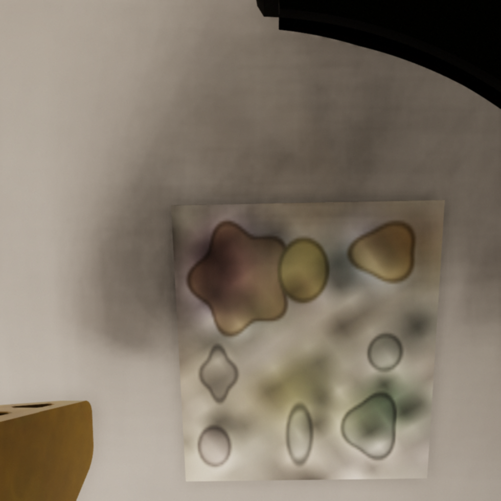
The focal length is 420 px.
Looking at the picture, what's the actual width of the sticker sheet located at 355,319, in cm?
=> approximately 6.9 centimeters
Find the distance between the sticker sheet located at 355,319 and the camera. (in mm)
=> approximately 111 millimeters
